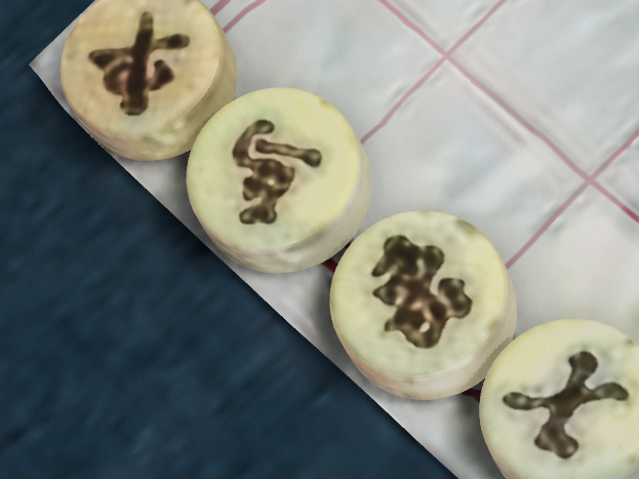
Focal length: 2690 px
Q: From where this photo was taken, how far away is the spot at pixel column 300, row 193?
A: 37.3 cm
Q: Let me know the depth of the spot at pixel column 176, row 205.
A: 38.9 cm
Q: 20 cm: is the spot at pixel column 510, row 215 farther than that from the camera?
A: yes
